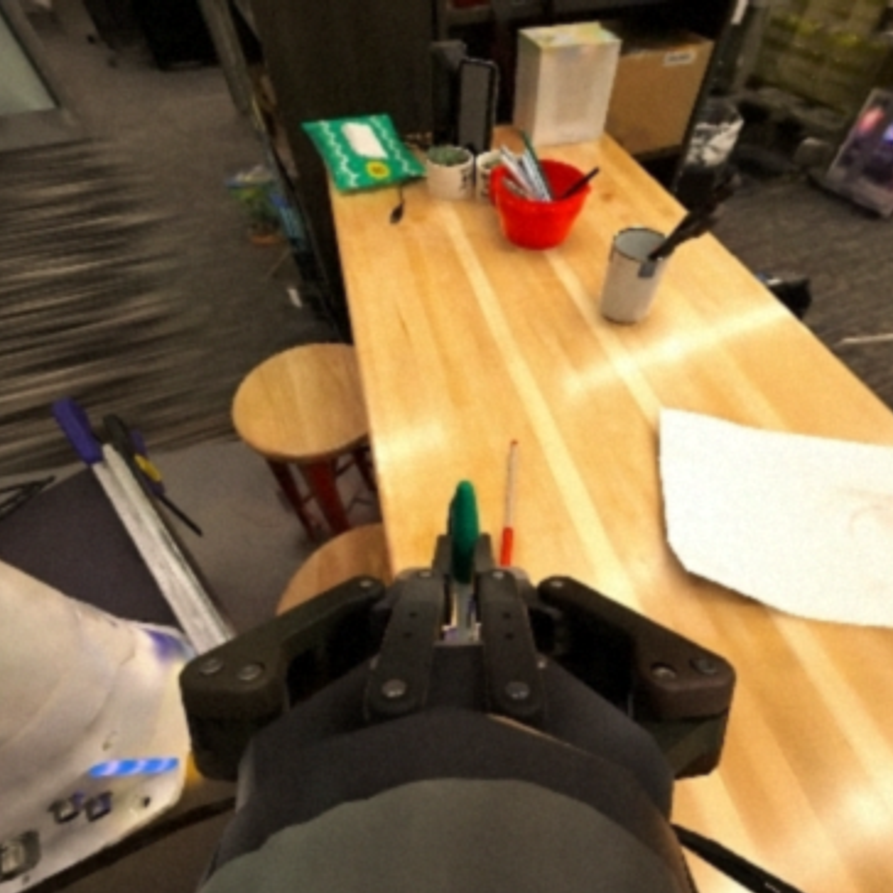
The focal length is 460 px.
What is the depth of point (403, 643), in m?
0.107
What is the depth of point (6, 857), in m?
0.285
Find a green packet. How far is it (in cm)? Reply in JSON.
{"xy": [349, 138], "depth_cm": 85.2}
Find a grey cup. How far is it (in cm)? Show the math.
Location: (621, 285)
Opposite edges: (606, 265), (659, 286)
Size in the image = √((659 - 606)² + (286 - 265)²) = 57 px
True size ≈ 6.9 cm
Distance from the camera = focal length · true size / size in the image = 460 · 6.9 / 57 = 55.7 cm
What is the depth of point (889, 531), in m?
0.440
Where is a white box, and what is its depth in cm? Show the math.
Location: (567, 94)
Opposite edges: (515, 81), (610, 87)
Size in the image = √((610 - 515)² + (87 - 81)²) = 95 px
True size ≈ 18.4 cm
Distance from the camera = focal length · true size / size in the image = 460 · 18.4 / 95 = 89.1 cm
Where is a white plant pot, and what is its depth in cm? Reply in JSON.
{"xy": [452, 168], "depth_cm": 75.4}
